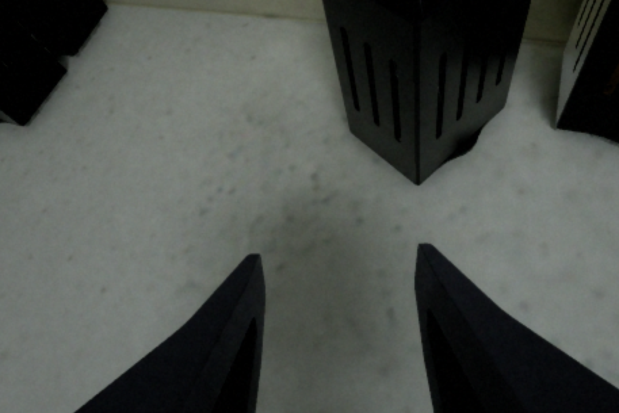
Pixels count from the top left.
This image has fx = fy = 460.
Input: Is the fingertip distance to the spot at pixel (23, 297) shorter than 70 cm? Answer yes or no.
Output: yes
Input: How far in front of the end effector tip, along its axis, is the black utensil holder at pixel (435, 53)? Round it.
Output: Looks like 11 cm.
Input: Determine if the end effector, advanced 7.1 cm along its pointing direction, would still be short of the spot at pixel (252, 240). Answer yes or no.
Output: yes
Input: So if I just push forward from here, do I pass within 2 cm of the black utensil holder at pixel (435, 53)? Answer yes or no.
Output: no
